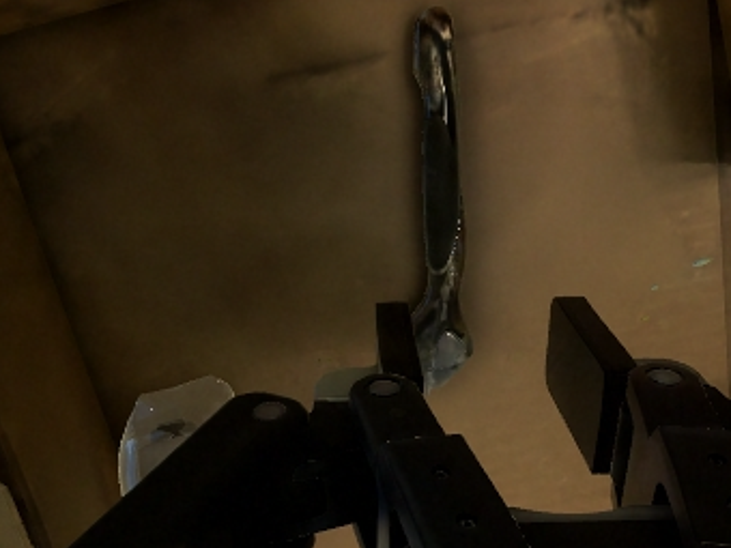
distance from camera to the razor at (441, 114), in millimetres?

~258 millimetres

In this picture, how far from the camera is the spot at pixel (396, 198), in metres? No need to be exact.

~0.28 metres

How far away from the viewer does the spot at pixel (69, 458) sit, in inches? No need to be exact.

~10 inches

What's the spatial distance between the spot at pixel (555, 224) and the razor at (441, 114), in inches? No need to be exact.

~2 inches

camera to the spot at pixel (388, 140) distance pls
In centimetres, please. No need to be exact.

~27 centimetres

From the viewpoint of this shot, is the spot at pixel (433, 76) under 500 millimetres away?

Yes

